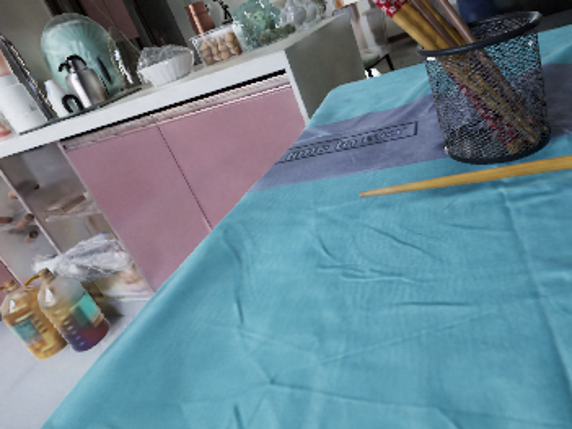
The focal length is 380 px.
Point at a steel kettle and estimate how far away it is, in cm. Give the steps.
Position in the image: (93, 88)
Opposite edges: (68, 57), (89, 105)
Size in the image = sqrt((89 - 68)**2 + (105 - 57)**2) = 52 px
Real size ~ 16.0 cm
Depth = focal length * real size / size in the image = 380 * 16.0 / 52 = 116.9 cm
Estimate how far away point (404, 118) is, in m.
0.466
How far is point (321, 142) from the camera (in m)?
0.485
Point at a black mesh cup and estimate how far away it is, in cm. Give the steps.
Position in the image: (486, 159)
Opposite edges: (437, 105), (542, 78)
Size in the image = sqrt((542 - 437)**2 + (105 - 78)**2) = 108 px
Real size ~ 8.9 cm
Depth = focal length * real size / size in the image = 380 * 8.9 / 108 = 31.3 cm
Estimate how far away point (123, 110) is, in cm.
104.4
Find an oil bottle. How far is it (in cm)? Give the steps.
Position in the image: (66, 304)
Opposite edges: (40, 270), (97, 342)
Size in the image = sqrt((97 - 40)**2 + (342 - 270)**2) = 92 px
Real size ~ 35.7 cm
Depth = focal length * real size / size in the image = 380 * 35.7 / 92 = 147.5 cm
